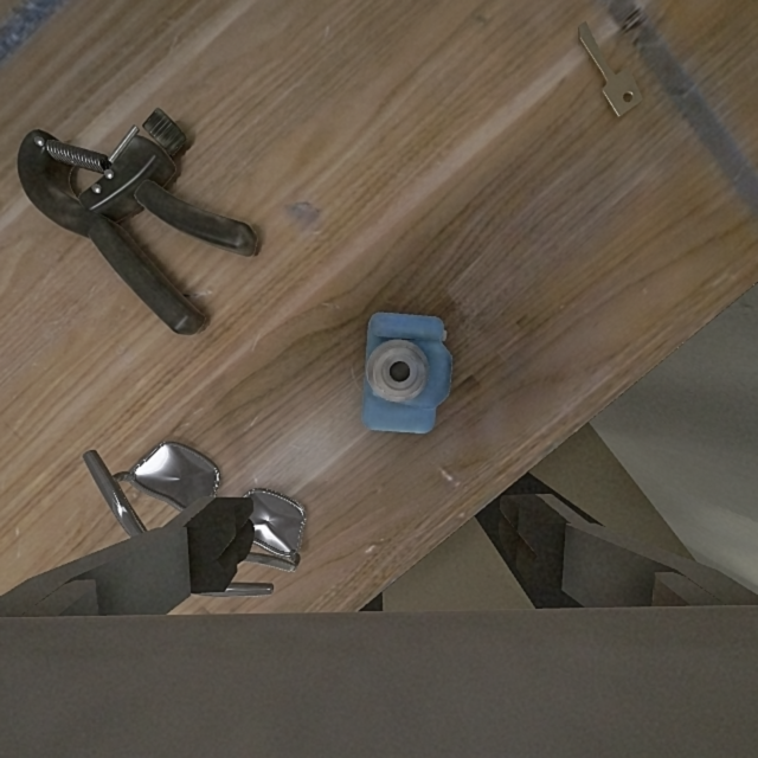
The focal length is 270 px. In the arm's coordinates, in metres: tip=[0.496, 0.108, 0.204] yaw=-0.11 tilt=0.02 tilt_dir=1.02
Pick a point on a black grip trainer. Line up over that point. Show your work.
Black grip trainer: pixel (38, 156)
Spot straight below the gripper: (374, 425)
Offset right in the image ~ -0.216 m
Offset up in the image ~ 0.178 m
Image right, in the arm's axes = (cos(yaw), sin(yaw)) = (cos(-0.11), sin(-0.11)) = (0.994, -0.110)
Image up, in the arm's axes = (-sin(yaw), cos(yaw)) = (0.110, 0.994)
Move = offset right * image right + offset up * image up = -0.216 * (0.994, -0.110) + 0.178 * (0.110, 0.994) = (-0.195, 0.201) m
New position = tip + move = (0.496, 0.108) + (-0.195, 0.201) = (0.301, 0.309) m
Distance to move = sqrt((-0.195)**2 + 0.201**2) = 0.280 m
Lined up to begin with (within 0.02 m)? 0.280 >= 0.02, so no
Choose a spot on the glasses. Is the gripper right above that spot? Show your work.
Glasses: pixel (182, 474)
Spot straight below the gripper: (374, 425)
Offset right in the image ~ -0.145 m
Offset up in the image ~ -0.036 m
Image right, in the arm's axes = (cos(yaw), sin(yaw)) = (cos(-0.11), sin(-0.11)) = (0.994, -0.110)
Image up, in the arm's axes = (-sin(yaw), cos(yaw)) = (0.110, 0.994)
Move = offset right * image right + offset up * image up = -0.145 * (0.994, -0.110) + (-0.036) * (0.110, 0.994) = (-0.148, -0.020) m
New position = tip + move = (0.496, 0.108) + (-0.148, -0.020) = (0.348, 0.088) m
Distance to move = sqrt((-0.148)**2 + (-0.020)**2) = 0.149 m
Lined up (within 0.02 m)? 0.149 >= 0.02, so no
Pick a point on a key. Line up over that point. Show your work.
Key: pixel (621, 107)
Spot straight below the gripper: (374, 425)
Offset right in the image ~ 0.177 m
Offset up in the image ~ 0.234 m
Image right, in the arm's axes = (cos(yaw), sin(yaw)) = (cos(-0.11), sin(-0.11)) = (0.994, -0.110)
Image up, in the arm's axes = (-sin(yaw), cos(yaw)) = (0.110, 0.994)
Move = offset right * image right + offset up * image up = 0.177 * (0.994, -0.110) + 0.234 * (0.110, 0.994) = (0.202, 0.213) m
New position = tip + move = (0.496, 0.108) + (0.202, 0.213) = (0.698, 0.321) m
Distance to move = sqrt(0.202**2 + 0.213**2) = 0.294 m
Lined up to begin with (within 0.02 m)? 0.294 >= 0.02, so no
